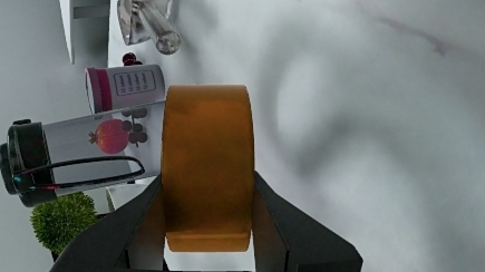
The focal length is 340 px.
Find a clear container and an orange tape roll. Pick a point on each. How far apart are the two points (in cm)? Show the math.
Clear container: pixel (114, 142), depth ≈ 29.4 cm
Orange tape roll: pixel (191, 186), depth ≈ 14.6 cm
Offset in the image plane ≈ 8.0 cm
Depth offset = 29.4 − 14.6 = 14.8 cm
Distance = √(offset in the image plane² + depth offset²) = √(8.0² + 14.8²) = 16.8 cm
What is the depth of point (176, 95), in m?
0.166
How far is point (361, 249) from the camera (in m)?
0.188
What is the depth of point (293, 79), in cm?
21.9
